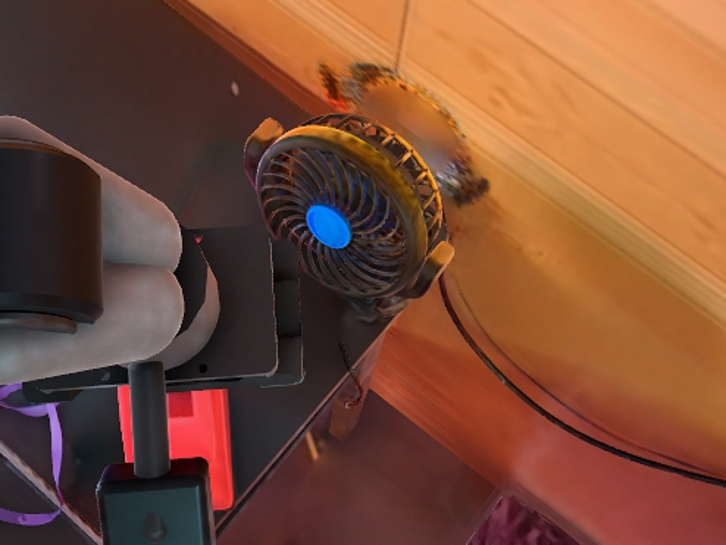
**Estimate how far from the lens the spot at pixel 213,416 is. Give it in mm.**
About 521 mm.

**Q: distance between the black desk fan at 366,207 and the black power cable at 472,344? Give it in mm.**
It's about 312 mm.

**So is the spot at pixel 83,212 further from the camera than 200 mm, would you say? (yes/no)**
Yes

